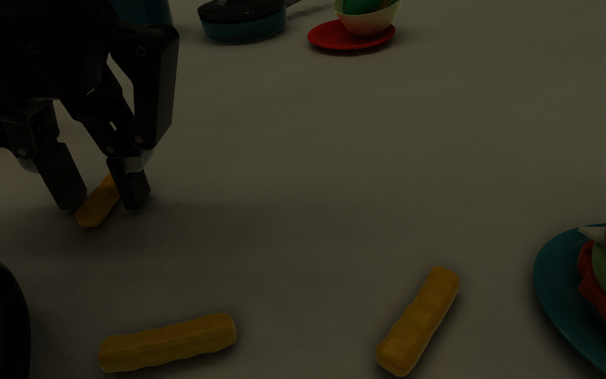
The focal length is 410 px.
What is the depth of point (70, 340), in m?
0.180
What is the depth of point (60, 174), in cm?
24.2
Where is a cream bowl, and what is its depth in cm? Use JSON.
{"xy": [376, 21], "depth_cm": 44.1}
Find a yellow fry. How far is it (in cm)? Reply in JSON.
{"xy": [100, 200], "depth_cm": 24.1}
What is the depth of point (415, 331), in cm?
15.5
